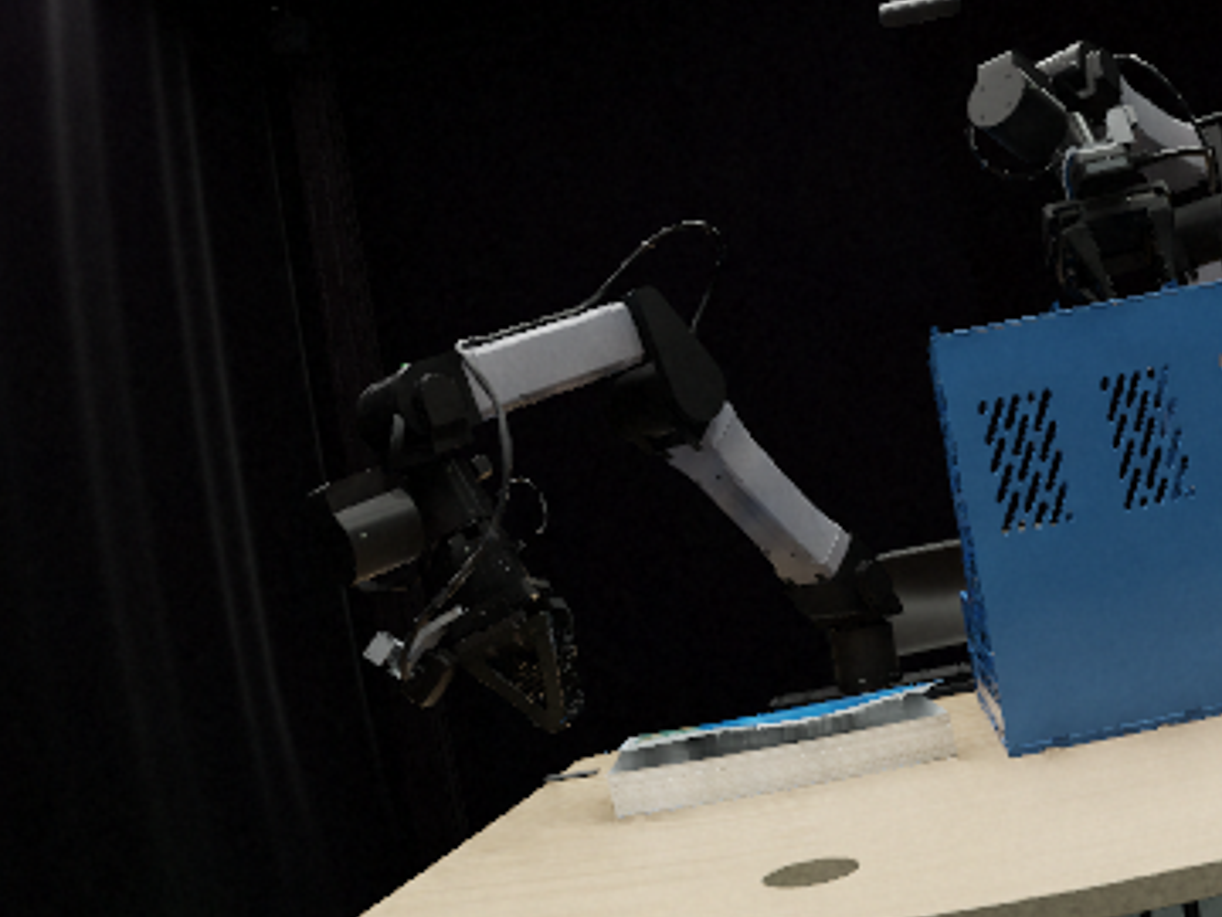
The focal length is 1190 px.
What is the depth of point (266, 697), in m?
2.088
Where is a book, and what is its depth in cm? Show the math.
Position in the image: (704, 779)
Opposite edges: (607, 782), (949, 718)
Size in the image = √((949 - 607)² + (782 - 718)²) = 348 px
Real size ≈ 23.4 cm
Distance from the camera = focal length × real size / size in the image = 1190 × 23.4 / 348 = 80.0 cm
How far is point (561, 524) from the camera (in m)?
2.369
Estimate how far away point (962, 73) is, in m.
2.104
